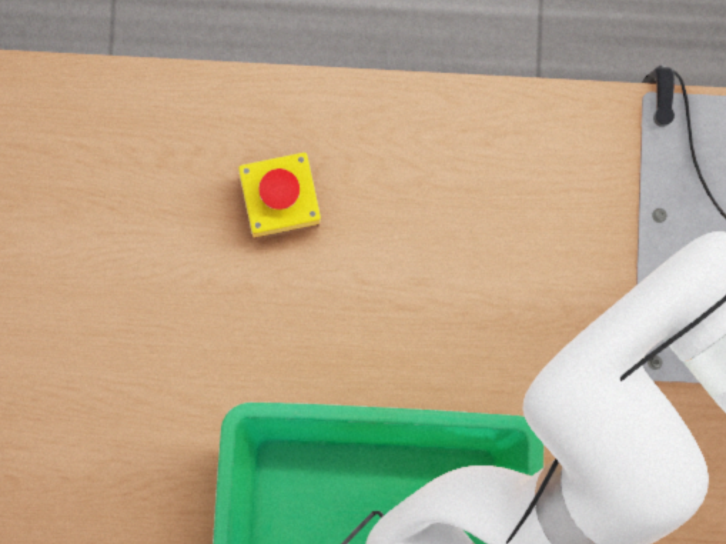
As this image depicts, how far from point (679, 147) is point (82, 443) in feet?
2.174

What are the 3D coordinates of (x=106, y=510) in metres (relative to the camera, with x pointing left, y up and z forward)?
(0.251, -0.233, 1.847)

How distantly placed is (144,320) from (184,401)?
90mm

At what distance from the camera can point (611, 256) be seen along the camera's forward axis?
1.892 metres

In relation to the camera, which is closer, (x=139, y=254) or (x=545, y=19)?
(x=139, y=254)

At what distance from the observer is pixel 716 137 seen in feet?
6.240

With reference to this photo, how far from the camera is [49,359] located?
1860 mm

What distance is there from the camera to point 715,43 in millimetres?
2679

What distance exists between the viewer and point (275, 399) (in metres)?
1.864

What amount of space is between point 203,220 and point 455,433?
0.337 metres

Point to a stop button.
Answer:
(268,210)

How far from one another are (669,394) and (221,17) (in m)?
1.041

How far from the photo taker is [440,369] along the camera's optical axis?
1874 millimetres

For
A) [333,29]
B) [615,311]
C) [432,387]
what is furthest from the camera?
[333,29]

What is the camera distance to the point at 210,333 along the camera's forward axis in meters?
1.869

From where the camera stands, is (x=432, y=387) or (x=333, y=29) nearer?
(x=432, y=387)

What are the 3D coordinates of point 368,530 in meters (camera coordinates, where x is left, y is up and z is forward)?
(-0.006, -0.252, 1.846)

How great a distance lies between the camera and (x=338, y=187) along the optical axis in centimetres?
188.9
